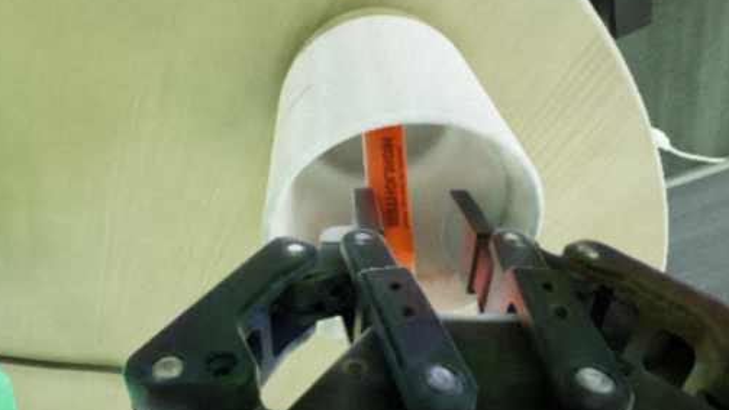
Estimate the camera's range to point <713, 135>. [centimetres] 118.3 cm from the camera.
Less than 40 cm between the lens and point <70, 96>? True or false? true
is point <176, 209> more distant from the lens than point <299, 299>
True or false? true
